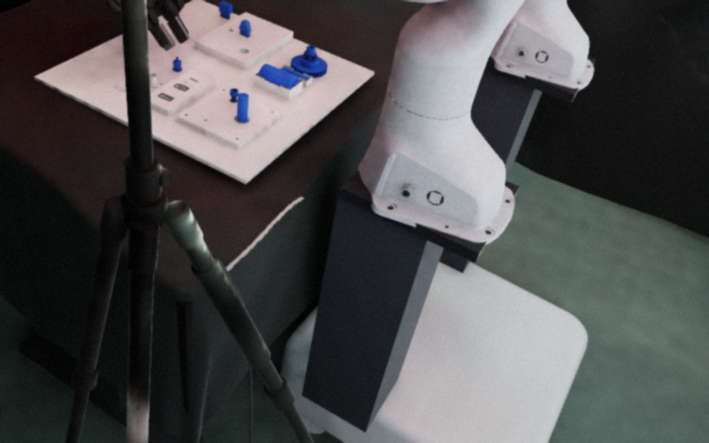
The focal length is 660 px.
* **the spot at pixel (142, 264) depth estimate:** 60.4 centimetres.
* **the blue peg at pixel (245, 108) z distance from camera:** 96.1 centimetres.
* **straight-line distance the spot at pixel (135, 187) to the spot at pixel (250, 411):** 41.5 centimetres.
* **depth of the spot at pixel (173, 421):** 94.2 centimetres.
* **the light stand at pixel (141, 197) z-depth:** 59.5 centimetres.
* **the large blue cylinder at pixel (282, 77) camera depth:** 104.5 centimetres.
